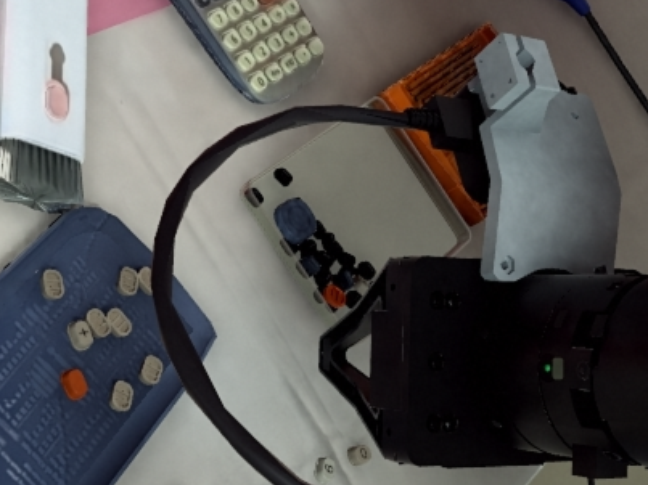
### the depth at the white cleaning brush seen at 34,20? A rough figure will do.
It's roughly 20 in from the lens.

### How far does the black cable seen at 645,105 lie from the point of view of this shot? A rough figure will do.
35 in, roughly.

### Measure the white cleaning brush seen at 34,20 to the black cable seen at 645,105, straight line. A rough figure will do.
Estimated: 19 in.

### Find the depth of the spot at 105,429. A rough figure will do.
20 in, roughly.

### The spot at 291,244 vs the spot at 58,461: how much deeper into the scene is the first? A rough figure will do.
That's about 5 in.

### Give me the depth of the spot at 123,39. A rough figure will do.
Close to 23 in.

### Depth estimate for the spot at 188,58, please. A rough figure will do.
Looks like 24 in.

### Could you check which is nearer to the camera, the spot at 177,193 or the spot at 243,317?
The spot at 177,193 is nearer.

